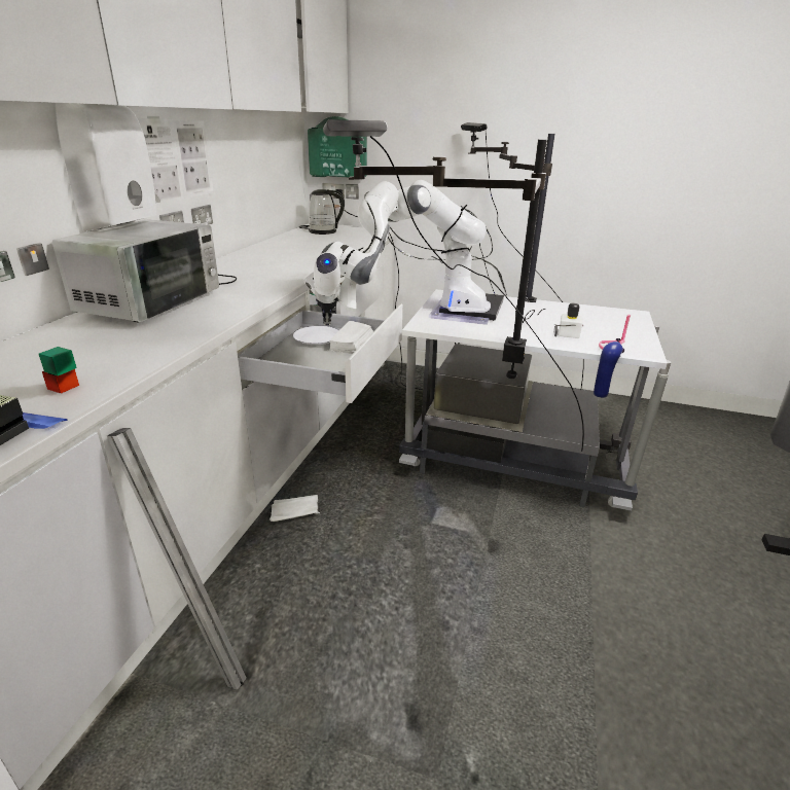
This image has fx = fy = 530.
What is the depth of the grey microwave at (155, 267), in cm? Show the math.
Physical size ≈ 51.0 cm
Opposite edges: (64, 287), (214, 255)
Size in the image = √((214 − 64)² + (287 − 255)²) = 153 px
Depth = focal length × physical size / size in the image = 530 × 51.0 / 153 = 176.7 cm
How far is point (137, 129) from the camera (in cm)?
181.2
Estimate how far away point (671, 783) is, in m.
1.375
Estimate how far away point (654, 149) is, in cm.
269.7
